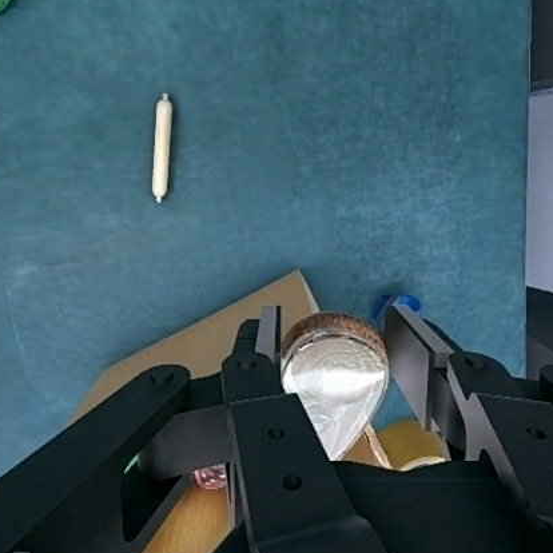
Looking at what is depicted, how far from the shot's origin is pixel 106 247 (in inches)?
13.60

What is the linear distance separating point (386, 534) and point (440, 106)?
36.9cm

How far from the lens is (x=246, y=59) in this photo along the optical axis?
0.29 meters

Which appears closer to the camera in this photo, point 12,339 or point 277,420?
point 277,420

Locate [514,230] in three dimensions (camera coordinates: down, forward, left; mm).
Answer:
(-54, 376, -257)

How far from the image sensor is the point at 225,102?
0.31 meters

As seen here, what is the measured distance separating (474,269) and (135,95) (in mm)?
386

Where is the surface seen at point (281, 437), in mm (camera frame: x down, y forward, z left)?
(24, 60, -1)

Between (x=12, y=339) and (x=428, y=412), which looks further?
(x=12, y=339)

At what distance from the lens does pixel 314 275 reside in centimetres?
37.4

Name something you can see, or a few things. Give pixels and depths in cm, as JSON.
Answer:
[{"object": "cream rod", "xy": [164, 128], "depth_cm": 29.9}]

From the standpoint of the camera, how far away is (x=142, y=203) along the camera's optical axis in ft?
1.09

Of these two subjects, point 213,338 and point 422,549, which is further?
point 213,338

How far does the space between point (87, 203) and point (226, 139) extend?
5.68 inches

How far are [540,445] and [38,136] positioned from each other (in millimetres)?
386

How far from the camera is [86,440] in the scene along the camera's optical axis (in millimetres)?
65

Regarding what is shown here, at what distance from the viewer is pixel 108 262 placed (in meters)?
0.35

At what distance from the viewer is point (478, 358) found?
0.09 m
